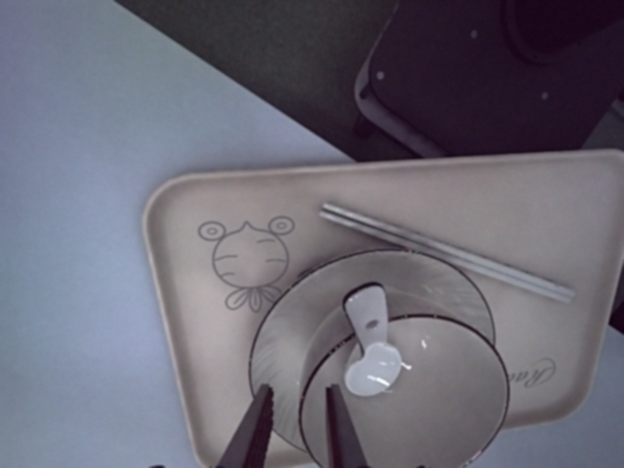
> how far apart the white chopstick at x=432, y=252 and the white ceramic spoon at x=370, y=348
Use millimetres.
87mm
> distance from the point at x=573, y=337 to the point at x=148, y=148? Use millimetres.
405mm
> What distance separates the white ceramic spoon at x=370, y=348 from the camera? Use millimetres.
163mm
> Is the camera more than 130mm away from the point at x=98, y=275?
yep
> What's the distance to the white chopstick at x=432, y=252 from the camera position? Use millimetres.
185mm
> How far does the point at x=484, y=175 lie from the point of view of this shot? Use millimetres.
183mm
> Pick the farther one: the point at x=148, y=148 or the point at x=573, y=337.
the point at x=573, y=337
